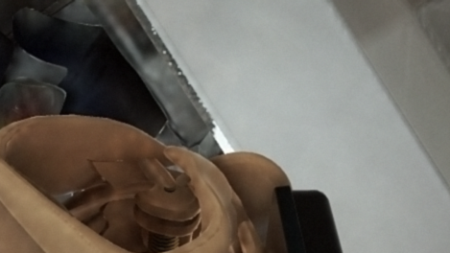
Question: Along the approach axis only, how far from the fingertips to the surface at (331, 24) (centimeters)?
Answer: Around 14.8cm forward.

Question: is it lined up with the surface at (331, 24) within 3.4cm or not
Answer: No

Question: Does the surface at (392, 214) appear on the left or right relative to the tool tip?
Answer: Right, judging by the image.

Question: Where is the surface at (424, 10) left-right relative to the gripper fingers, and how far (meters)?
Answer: 0.128m right.

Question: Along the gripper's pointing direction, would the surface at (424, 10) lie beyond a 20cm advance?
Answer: Yes

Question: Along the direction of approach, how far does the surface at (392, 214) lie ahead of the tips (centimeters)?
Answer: About 11.6cm along the axis.

